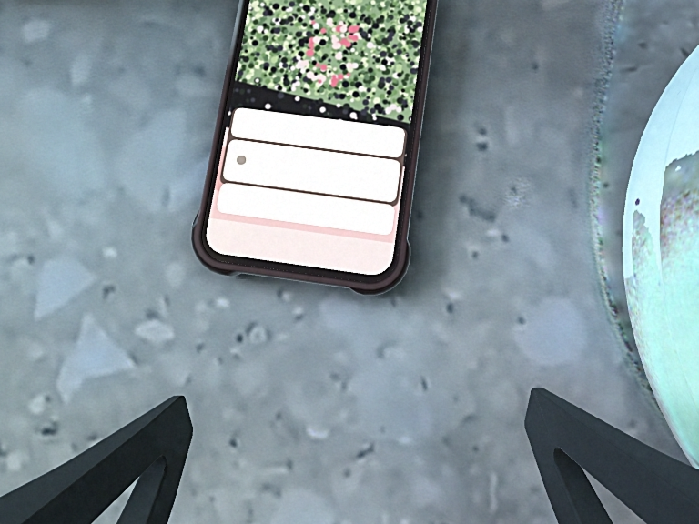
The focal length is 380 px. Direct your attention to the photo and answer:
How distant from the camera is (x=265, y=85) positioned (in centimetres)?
15.0

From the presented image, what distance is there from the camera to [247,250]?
0.143 meters

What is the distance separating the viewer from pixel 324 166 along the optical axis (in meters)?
0.146

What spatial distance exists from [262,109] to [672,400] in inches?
6.78

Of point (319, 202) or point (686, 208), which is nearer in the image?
point (686, 208)

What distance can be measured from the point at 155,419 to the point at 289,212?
0.271 feet

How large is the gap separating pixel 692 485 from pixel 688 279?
0.212 feet

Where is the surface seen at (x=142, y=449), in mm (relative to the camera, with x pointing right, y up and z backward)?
(-45, -41, -82)

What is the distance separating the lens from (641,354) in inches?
4.98

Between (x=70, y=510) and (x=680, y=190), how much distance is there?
0.159m

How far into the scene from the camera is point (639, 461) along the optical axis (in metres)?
0.066

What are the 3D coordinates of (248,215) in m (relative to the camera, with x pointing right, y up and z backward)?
(-0.039, 0.018, -0.144)

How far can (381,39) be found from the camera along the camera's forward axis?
0.151 metres

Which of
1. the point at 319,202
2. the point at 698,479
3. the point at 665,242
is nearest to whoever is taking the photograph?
the point at 698,479

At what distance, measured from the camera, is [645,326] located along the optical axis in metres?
0.120

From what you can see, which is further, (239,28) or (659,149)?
(239,28)

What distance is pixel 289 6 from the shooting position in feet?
0.504
